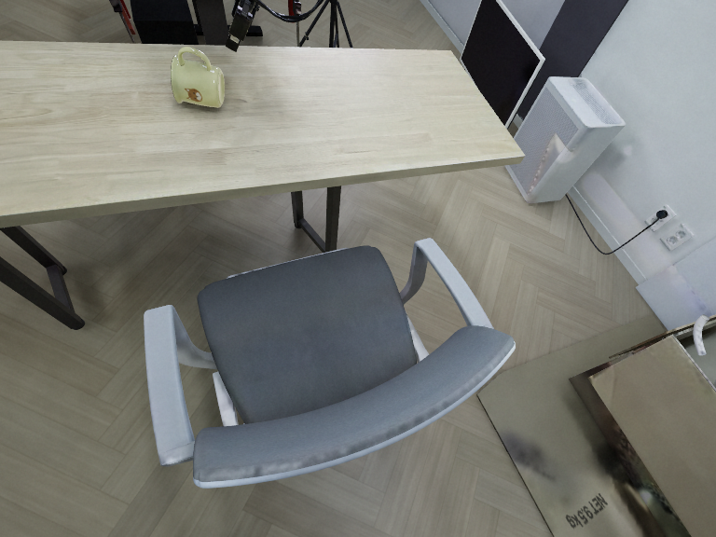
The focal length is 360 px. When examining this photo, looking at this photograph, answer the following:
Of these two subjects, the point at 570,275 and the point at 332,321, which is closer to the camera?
the point at 332,321

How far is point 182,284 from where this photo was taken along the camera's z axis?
1393 mm

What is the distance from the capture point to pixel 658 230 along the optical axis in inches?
58.87

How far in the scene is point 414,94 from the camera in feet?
3.34

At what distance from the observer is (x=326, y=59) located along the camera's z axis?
1.05 m

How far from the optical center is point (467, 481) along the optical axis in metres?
1.13

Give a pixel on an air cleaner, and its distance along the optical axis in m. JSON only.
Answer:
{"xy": [555, 138], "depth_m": 1.566}

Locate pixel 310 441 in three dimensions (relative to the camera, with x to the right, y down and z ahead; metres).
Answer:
(-0.052, 0.205, 0.434)

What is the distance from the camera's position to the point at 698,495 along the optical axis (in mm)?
857

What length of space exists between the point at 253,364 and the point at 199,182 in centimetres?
39.7

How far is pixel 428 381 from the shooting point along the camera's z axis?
50.8 centimetres

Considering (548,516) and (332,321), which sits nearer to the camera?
(332,321)

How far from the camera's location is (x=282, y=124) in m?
0.88

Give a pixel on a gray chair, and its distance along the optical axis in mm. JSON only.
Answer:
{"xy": [335, 324], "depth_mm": 881}

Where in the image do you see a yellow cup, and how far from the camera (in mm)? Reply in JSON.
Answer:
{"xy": [200, 75], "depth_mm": 804}

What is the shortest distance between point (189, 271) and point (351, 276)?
76.5 centimetres

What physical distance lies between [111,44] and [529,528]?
70.35 inches

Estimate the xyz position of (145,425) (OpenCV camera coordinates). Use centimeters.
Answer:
(-61.7, 46.6, 114.9)

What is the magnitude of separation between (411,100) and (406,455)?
1.10 meters

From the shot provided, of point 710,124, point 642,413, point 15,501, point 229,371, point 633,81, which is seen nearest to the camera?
point 229,371
